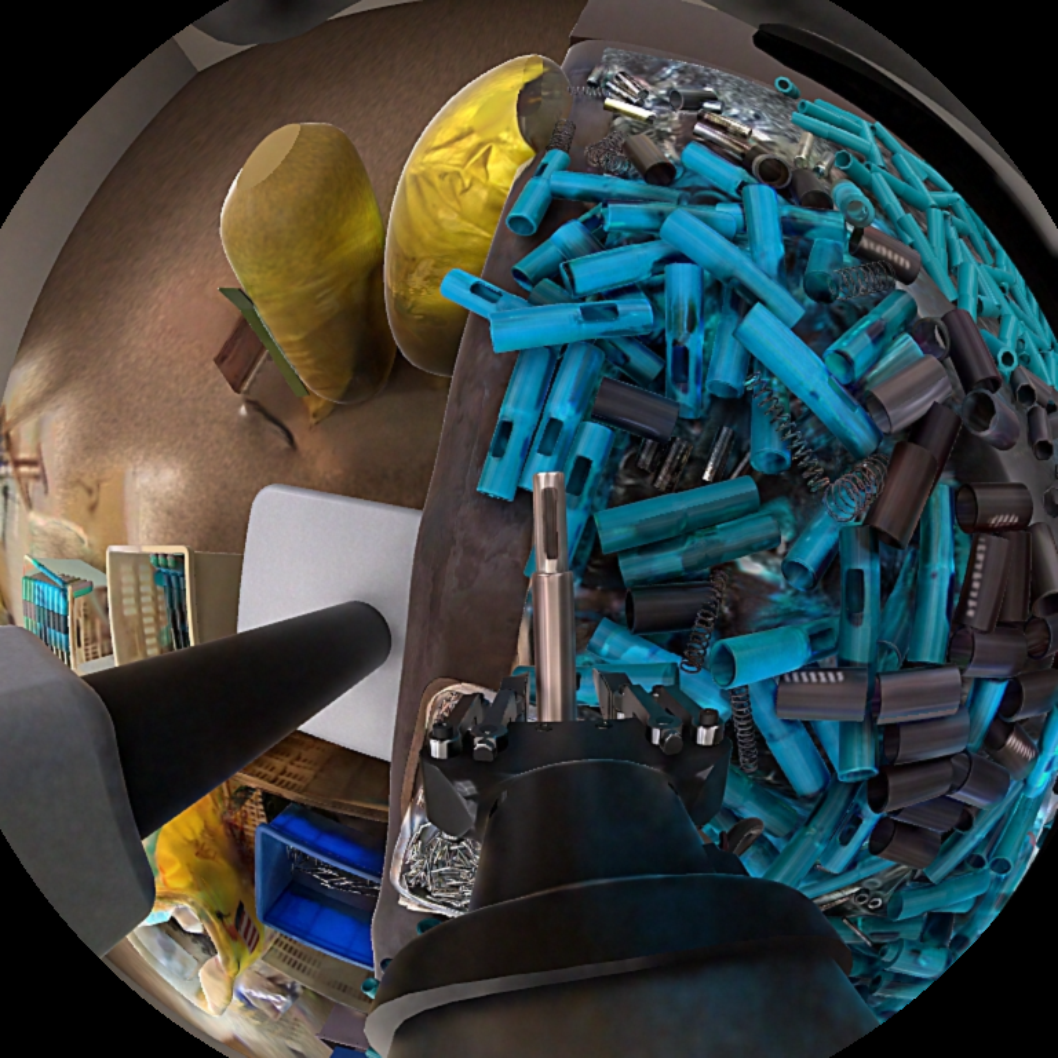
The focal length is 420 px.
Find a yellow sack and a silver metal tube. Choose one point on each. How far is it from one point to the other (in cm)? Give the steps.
Yellow sack: pixel (328, 321), depth ≈ 65.5 cm
Silver metal tube: pixel (561, 701), depth ≈ 19.9 cm
Offset in the image plane ≈ 61.4 cm
Depth offset = 65.5 − 19.9 = 45.6 cm
Straight-line distance = √(offset in the image plane² + depth offset²) = √(61.4² + 45.6²) = 76.5 cm
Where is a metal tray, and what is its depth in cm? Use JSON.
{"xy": [412, 823], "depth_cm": 28.0}
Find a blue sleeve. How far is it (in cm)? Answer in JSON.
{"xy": [535, 387], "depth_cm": 29.0}
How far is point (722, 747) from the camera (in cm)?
10.1
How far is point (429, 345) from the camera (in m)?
0.74
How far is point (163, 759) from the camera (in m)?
0.18
